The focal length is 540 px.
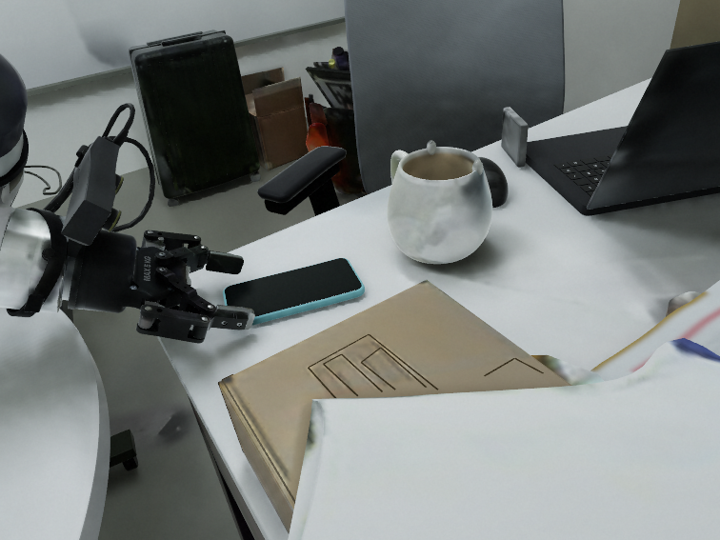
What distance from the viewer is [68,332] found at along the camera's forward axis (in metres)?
0.555

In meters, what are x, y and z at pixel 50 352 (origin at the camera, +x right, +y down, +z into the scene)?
(-0.306, 0.082, 0.531)

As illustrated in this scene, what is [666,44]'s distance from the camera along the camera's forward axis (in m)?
1.881

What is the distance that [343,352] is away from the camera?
37.7 centimetres

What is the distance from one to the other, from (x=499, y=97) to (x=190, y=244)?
2.790ft

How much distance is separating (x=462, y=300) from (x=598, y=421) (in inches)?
9.93

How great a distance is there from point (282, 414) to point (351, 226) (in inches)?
14.76

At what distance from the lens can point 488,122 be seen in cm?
121.9

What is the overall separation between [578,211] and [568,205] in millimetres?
20

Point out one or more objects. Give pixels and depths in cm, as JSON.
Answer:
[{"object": "suitcase", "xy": [194, 118], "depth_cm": 232.0}, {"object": "grey rectangular slab", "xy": [513, 134], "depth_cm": 76.1}, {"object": "cream mug", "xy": [425, 200], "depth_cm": 54.2}, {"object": "smartphone", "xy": [268, 304], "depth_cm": 54.8}]

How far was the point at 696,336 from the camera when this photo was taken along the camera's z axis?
16.49 inches

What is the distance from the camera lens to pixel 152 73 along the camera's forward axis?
2.174 meters

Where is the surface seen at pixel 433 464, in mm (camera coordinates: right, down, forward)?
(37, 98, 271)

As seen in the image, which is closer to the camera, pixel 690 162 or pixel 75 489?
pixel 75 489

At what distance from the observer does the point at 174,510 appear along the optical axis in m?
1.199

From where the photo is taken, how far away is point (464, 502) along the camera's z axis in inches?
9.95

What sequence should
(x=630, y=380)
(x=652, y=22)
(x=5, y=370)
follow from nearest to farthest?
(x=630, y=380), (x=5, y=370), (x=652, y=22)

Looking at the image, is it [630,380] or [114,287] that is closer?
[630,380]
